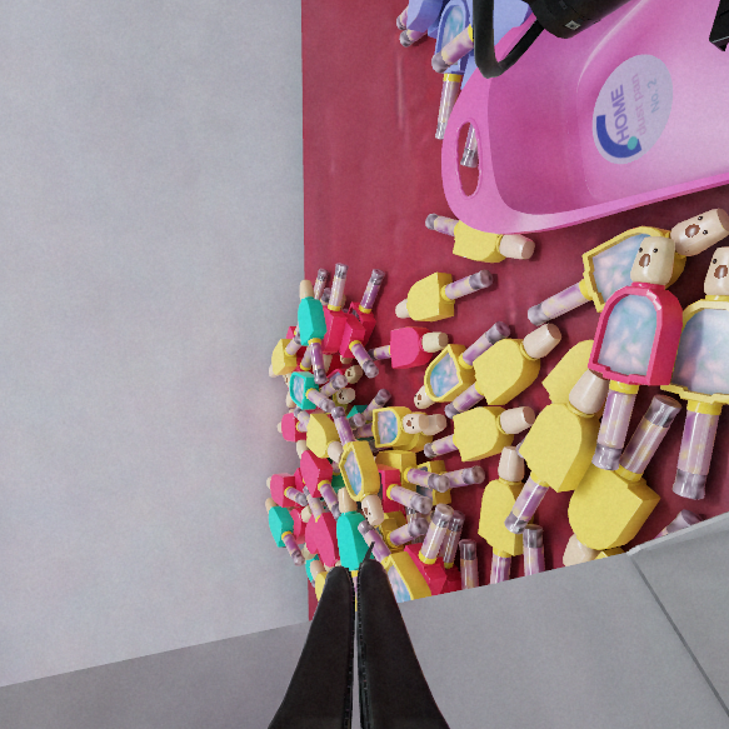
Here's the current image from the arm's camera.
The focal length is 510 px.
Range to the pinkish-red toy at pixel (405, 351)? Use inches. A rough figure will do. Estimated at 29 inches.
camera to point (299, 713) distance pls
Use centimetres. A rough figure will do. 6 centimetres from the camera.
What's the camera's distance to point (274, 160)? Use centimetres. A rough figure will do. That's 113 centimetres.
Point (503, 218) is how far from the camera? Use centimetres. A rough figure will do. 49 centimetres, roughly.
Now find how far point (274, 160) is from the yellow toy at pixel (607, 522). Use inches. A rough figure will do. Just about 39 inches.
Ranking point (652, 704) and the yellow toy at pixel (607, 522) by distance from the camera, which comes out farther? That's the yellow toy at pixel (607, 522).
